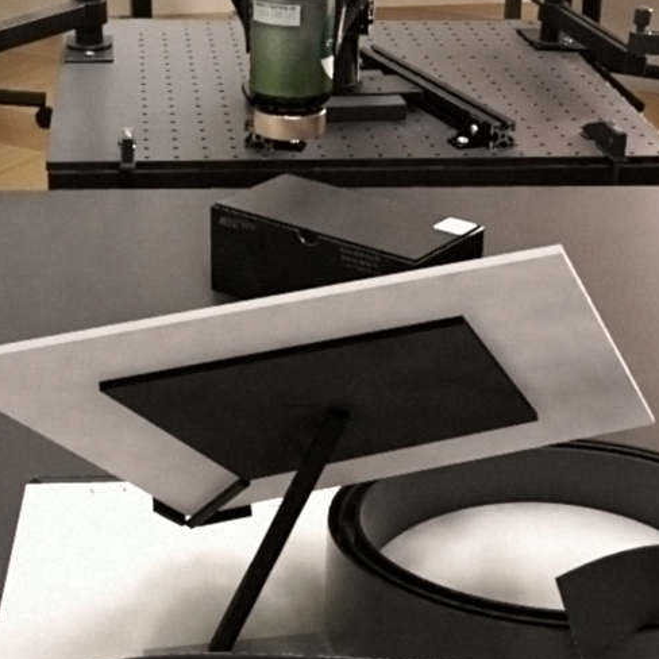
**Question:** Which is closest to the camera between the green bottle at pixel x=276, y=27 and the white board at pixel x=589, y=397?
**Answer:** I'd say the white board.

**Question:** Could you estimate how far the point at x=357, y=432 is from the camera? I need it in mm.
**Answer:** About 700 mm.

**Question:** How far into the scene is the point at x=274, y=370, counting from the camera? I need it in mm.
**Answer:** The camera is 631 mm from the point at x=274, y=370.

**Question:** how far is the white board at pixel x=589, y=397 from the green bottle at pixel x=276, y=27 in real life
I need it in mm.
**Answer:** Estimated: 536 mm.

